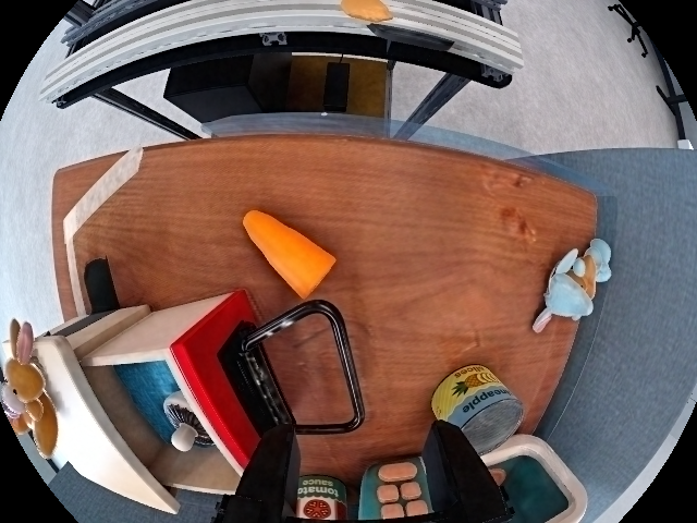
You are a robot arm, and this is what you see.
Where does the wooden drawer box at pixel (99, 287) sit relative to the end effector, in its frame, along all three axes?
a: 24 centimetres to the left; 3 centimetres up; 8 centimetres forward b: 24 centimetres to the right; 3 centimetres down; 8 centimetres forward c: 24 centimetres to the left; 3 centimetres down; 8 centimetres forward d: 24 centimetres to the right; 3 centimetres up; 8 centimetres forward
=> a
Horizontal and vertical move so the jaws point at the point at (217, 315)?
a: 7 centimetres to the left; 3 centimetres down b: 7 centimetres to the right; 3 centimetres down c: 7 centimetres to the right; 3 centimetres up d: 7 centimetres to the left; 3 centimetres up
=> d
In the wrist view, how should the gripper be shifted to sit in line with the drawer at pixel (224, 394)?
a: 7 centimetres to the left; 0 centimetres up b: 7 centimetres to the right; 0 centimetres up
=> a
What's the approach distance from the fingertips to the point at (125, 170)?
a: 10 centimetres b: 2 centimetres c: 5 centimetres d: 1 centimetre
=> a
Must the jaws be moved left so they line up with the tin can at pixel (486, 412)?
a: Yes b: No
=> b
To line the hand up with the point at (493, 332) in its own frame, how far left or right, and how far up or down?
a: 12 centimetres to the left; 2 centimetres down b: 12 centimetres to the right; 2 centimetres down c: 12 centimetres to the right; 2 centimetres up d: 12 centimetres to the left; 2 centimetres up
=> b
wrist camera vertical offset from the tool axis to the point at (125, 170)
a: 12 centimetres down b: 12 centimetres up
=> b
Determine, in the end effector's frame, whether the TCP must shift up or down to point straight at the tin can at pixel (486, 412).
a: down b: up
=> a
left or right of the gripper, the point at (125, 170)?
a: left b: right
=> a
